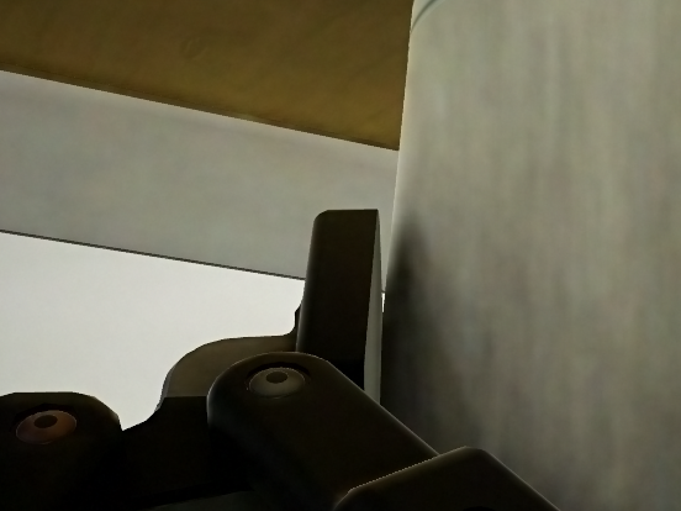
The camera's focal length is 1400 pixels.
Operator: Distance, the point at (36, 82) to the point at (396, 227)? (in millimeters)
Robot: approx. 173mm
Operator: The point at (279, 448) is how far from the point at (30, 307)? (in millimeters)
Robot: approx. 252mm
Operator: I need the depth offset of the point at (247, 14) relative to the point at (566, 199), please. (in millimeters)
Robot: approx. 383mm
